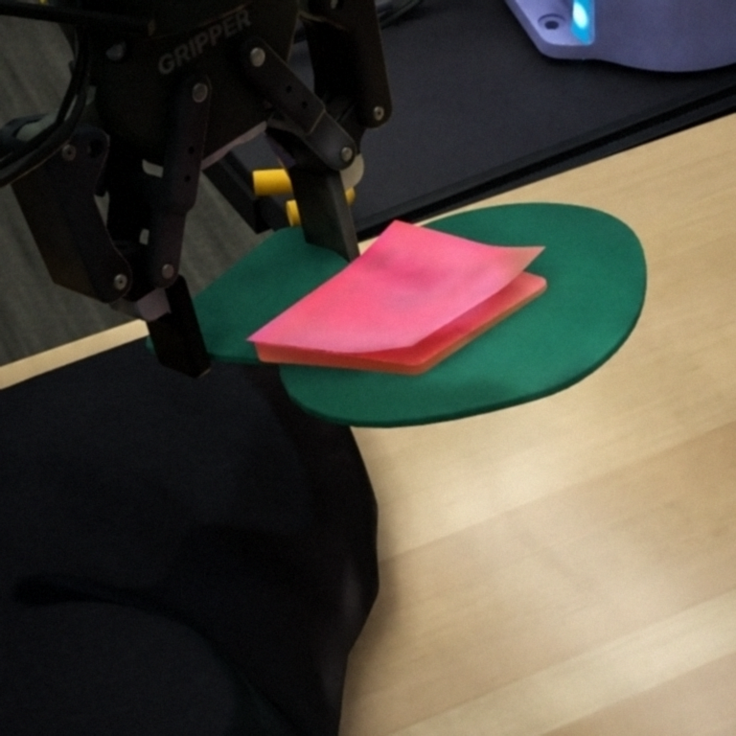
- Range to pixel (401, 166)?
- ~1.192 meters
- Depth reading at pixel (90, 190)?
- ~0.638 meters
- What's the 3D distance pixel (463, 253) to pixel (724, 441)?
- ~0.253 meters
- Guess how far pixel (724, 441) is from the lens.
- ~0.895 meters
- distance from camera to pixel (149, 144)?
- ~0.656 meters
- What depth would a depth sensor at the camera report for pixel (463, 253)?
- ~0.683 meters
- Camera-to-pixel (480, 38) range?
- ~1.278 meters
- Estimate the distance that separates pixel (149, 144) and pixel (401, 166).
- ~0.545 meters
